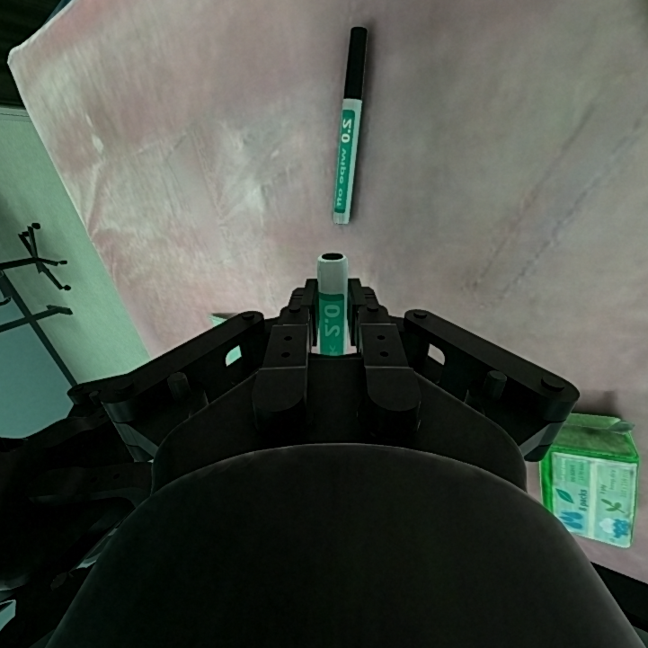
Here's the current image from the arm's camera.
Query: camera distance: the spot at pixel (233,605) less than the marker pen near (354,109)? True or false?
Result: true
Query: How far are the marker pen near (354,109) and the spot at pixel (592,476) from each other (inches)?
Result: around 14.9 inches
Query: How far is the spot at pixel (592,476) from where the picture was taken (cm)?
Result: around 23.8 centimetres
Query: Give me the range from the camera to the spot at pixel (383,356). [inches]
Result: around 3.2 inches
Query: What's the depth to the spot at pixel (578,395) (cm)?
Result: around 7.1 centimetres
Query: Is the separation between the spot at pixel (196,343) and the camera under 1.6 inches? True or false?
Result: false
